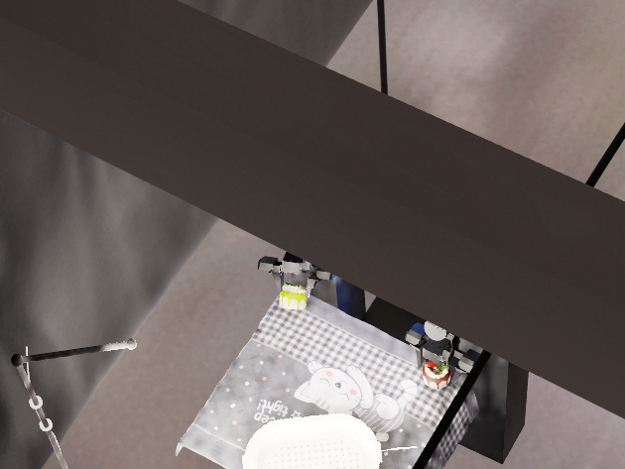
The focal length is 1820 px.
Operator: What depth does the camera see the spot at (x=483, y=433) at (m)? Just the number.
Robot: 5.00
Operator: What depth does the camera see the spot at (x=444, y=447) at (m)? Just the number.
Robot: 4.38
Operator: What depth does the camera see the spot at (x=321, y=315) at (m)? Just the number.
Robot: 4.51
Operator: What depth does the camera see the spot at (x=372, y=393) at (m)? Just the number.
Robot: 4.38
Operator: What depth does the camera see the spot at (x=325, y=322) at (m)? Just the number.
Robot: 4.49
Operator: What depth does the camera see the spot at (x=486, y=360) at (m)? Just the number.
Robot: 2.90
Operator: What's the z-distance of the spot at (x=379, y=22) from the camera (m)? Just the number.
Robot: 5.49
